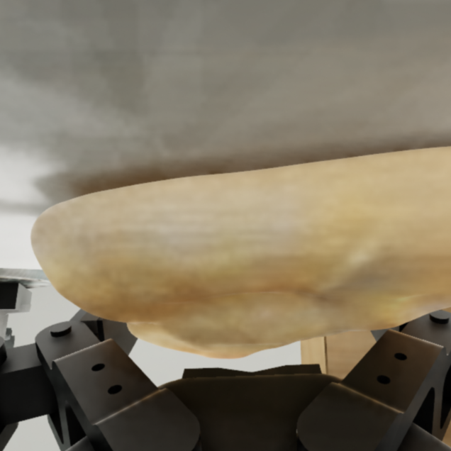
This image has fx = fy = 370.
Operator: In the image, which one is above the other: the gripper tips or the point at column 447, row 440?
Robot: The gripper tips.
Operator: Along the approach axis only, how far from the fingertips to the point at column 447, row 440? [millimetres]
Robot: Approximately 9 mm.
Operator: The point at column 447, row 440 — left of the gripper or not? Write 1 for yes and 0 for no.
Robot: 0
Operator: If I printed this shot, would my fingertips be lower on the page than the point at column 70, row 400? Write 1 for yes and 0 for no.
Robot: 0.
